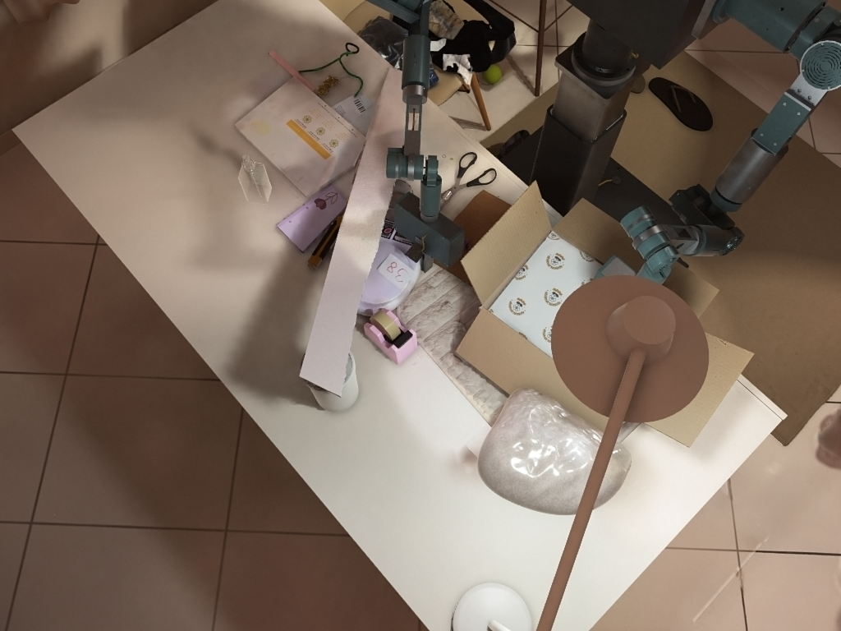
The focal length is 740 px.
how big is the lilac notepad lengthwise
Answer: 0.16 meters.
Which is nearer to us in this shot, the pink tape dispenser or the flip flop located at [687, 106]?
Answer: The pink tape dispenser.
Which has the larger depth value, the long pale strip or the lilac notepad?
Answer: The lilac notepad.
